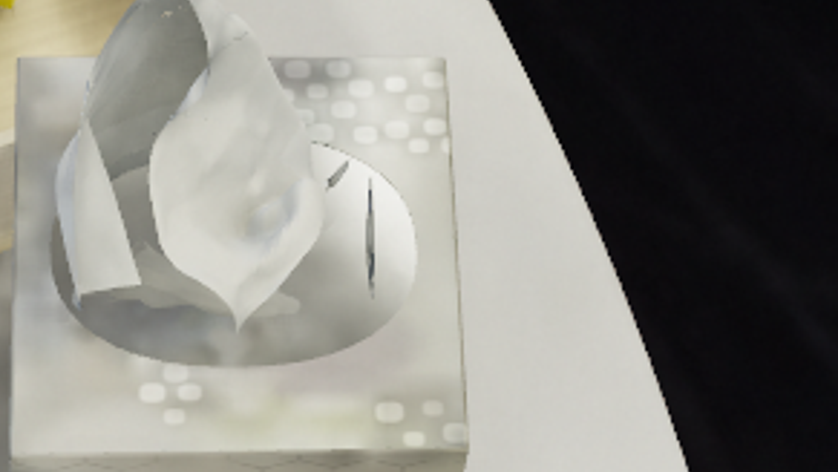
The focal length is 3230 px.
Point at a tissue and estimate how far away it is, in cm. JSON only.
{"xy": [148, 96], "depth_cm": 79.9}
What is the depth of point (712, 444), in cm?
176.4
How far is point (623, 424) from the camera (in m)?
0.938
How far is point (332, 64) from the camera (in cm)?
83.4
